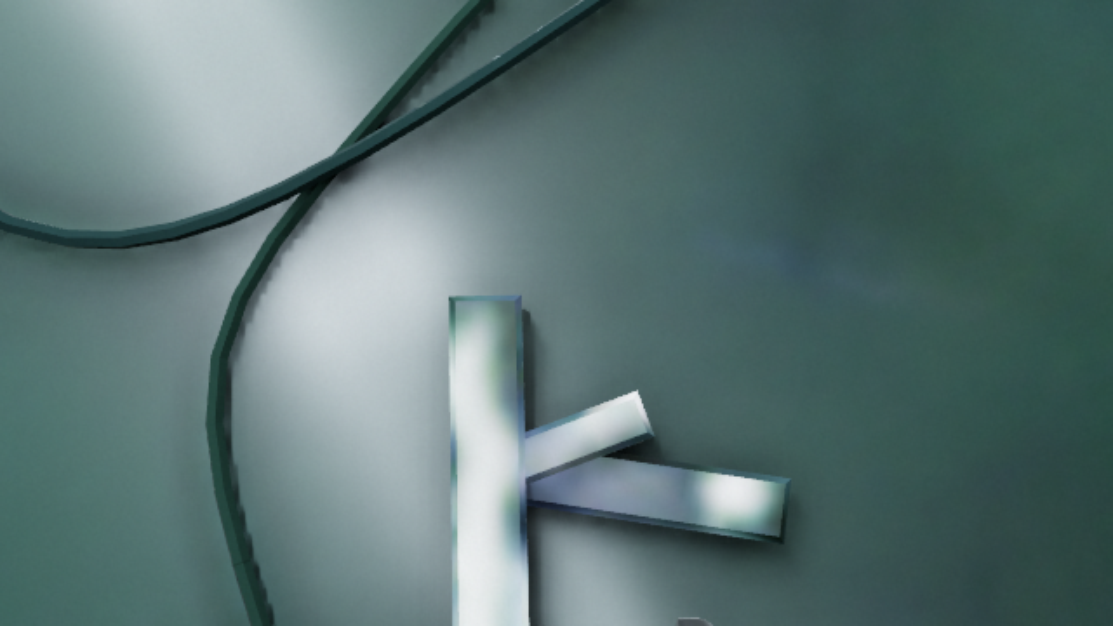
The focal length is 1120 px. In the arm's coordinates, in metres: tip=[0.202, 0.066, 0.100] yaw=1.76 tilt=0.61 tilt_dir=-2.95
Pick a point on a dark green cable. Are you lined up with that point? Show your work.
Dark green cable: pixel (216, 461)
Where the gripper would land if lowered vertically: below the picture
Offset right in the picture ~ -0.040 m
Offset up in the picture ~ 0.021 m
Picture right, in the arm's axes = (cos(yaw), sin(yaw)) = (cos(1.76), sin(1.76)) = (-0.188, 0.982)
Picture up, in the arm's axes = (-sin(yaw), cos(yaw)) = (-0.982, -0.188)
Move = offset right * picture right + offset up * picture up = -0.040 * (-0.188, 0.982) + 0.021 * (-0.982, -0.188) = (-0.013, -0.043) m
Target = tip + move = (0.202, 0.066) + (-0.013, -0.043) = (0.189, 0.023) m
Distance to move = sqrt((-0.013)**2 + (-0.043)**2) = 0.045 m
Lined up (within 0.02 m)? 0.045 >= 0.02, so no
